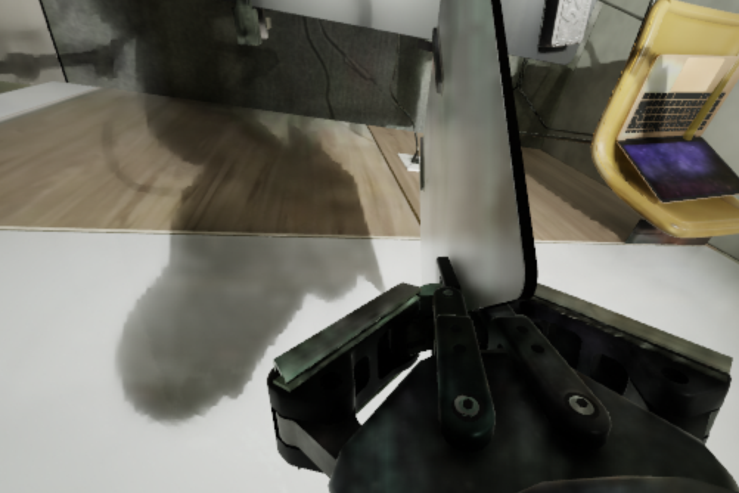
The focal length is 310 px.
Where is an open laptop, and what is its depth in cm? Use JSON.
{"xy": [682, 163], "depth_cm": 81.8}
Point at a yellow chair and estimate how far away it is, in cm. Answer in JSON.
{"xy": [677, 22], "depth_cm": 69.2}
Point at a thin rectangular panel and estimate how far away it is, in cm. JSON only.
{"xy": [496, 228], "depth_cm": 8.6}
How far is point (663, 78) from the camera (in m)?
0.744
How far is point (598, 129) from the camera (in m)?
0.787
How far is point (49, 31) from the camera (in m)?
0.967
